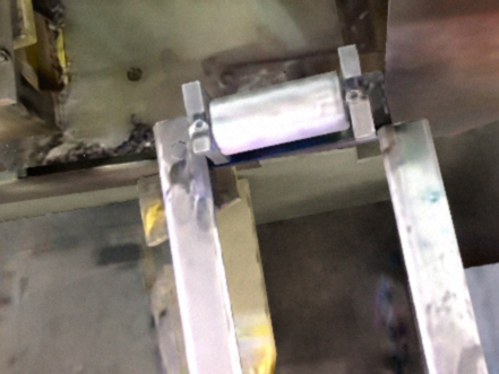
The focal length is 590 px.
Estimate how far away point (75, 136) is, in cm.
76.4
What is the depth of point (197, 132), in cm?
50.5
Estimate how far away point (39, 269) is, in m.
0.870
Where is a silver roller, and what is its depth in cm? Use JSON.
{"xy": [247, 118], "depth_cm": 49.5}
